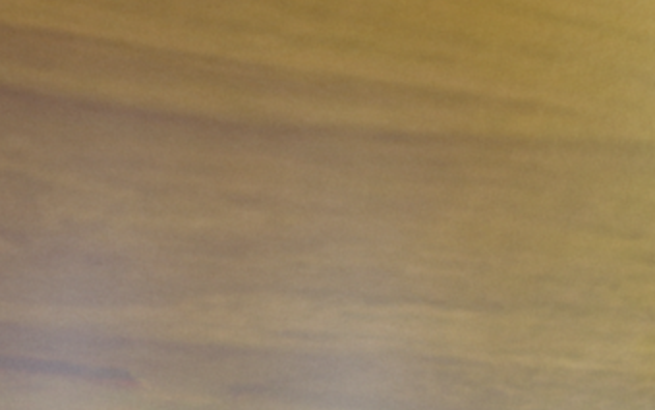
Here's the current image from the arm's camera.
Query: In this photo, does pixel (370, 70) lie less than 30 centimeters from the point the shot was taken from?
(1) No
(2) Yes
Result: (2) Yes
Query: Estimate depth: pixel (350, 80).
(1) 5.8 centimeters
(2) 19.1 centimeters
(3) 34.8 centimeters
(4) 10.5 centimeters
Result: (2) 19.1 centimeters
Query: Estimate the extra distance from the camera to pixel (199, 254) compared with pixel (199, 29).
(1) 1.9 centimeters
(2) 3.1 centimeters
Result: (2) 3.1 centimeters
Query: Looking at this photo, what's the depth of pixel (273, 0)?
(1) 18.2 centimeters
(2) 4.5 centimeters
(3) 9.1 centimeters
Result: (1) 18.2 centimeters
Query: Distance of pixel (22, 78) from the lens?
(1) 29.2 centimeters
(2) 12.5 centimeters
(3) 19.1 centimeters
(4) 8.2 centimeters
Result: (3) 19.1 centimeters
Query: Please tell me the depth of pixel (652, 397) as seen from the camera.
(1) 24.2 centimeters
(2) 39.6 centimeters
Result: (1) 24.2 centimeters
